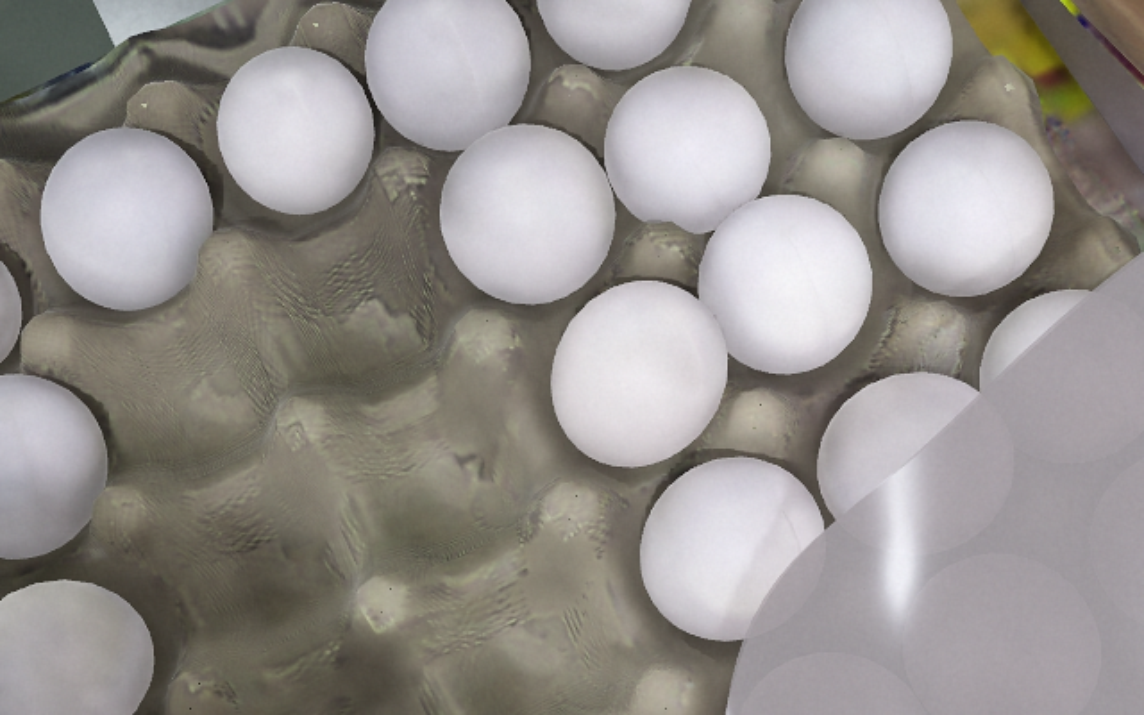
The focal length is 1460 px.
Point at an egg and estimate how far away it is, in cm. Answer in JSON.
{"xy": [272, 131], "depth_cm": 35.8}
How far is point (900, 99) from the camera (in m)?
0.360
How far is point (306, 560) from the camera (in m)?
0.379
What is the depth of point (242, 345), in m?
0.385
